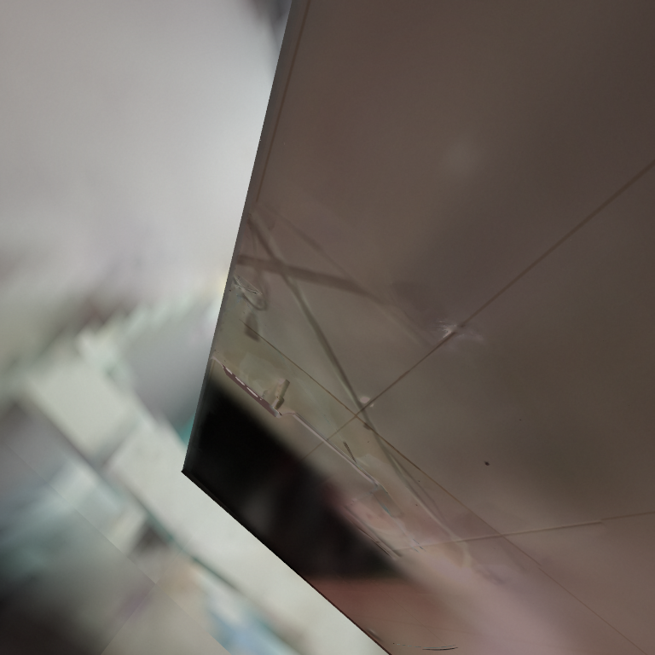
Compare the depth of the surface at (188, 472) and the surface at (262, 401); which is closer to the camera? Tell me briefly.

That's the surface at (262, 401).

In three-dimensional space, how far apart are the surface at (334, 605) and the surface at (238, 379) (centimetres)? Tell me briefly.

That's roughly 120.7cm.

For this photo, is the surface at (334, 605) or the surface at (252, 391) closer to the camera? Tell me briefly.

The surface at (252, 391) sits closer.

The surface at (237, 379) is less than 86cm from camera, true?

yes

